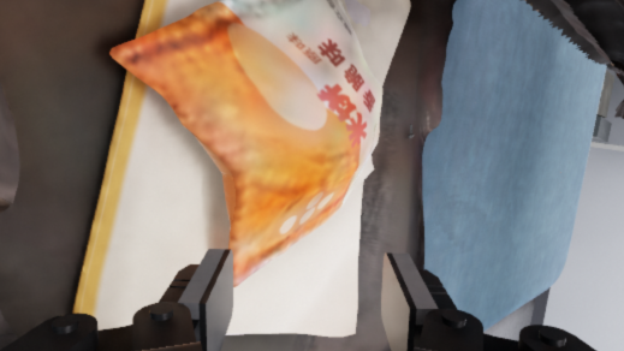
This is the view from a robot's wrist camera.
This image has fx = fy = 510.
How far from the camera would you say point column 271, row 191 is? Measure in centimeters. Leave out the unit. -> 21
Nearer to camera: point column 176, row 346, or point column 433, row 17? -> point column 176, row 346
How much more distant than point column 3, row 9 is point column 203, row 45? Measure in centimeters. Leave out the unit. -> 3
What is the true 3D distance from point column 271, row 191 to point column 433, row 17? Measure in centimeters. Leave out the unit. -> 19
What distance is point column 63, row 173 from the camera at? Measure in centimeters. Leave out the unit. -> 18
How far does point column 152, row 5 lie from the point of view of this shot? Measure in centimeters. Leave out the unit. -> 19
